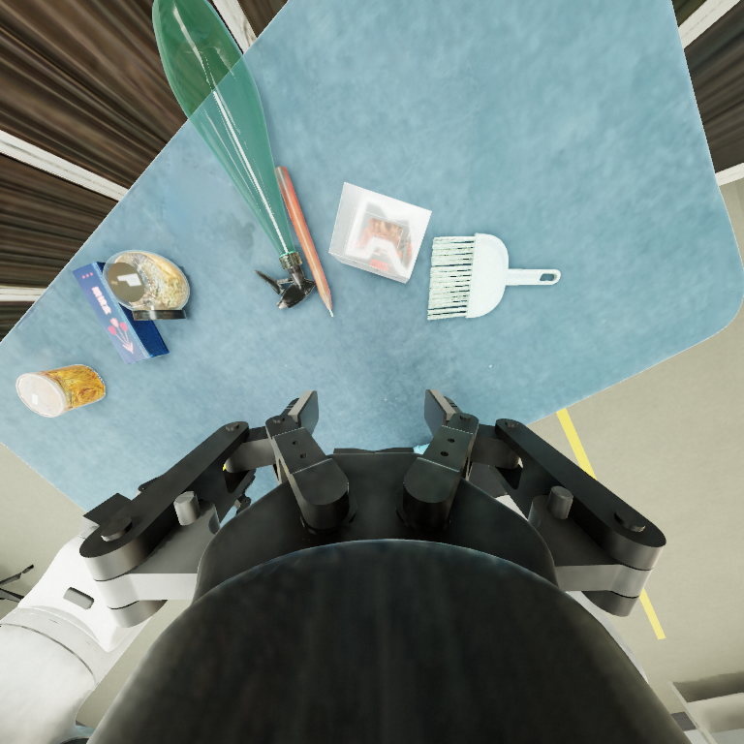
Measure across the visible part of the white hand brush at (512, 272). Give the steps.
Real span ≈ 18.7 cm
Endpoints: (431, 277), (558, 270)
Span in pixels = √((558 − 431)² + (277 − 270)²) = 127 px
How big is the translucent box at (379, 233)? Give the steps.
Real span ≈ 10.9 cm
Endpoints: (336, 219), (420, 247)
Span in pixels = √((420 − 336)² + (247 − 219)²) = 89 px
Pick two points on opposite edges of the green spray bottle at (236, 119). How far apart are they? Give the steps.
Real span ≈ 8.5 cm
Endpoints: (200, 137), (262, 107)
Span in pixels = √((262 − 200)² + (137 − 107)²) = 69 px
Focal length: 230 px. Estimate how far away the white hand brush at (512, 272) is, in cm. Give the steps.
Distance = focal length × real span / span in pixels = 230 × 18.7 / 127 = 33.9 cm
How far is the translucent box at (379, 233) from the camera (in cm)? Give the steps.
Distance = focal length × real span / span in pixels = 230 × 10.9 / 89 = 28.2 cm
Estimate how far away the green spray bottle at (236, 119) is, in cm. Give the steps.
Distance = focal length × real span / span in pixels = 230 × 8.5 / 69 = 28.3 cm
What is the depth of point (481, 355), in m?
0.391
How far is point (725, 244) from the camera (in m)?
0.320
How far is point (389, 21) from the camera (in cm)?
27.8
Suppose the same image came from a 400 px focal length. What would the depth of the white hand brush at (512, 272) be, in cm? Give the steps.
Distance = focal length × real span / span in pixels = 400 × 18.7 / 127 = 58.9 cm
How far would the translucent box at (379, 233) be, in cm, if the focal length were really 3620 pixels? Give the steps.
Distance = focal length × real span / span in pixels = 3620 × 10.9 / 89 = 443.3 cm
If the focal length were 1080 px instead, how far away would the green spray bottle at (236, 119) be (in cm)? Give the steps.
Distance = focal length × real span / span in pixels = 1080 × 8.5 / 69 = 133.0 cm
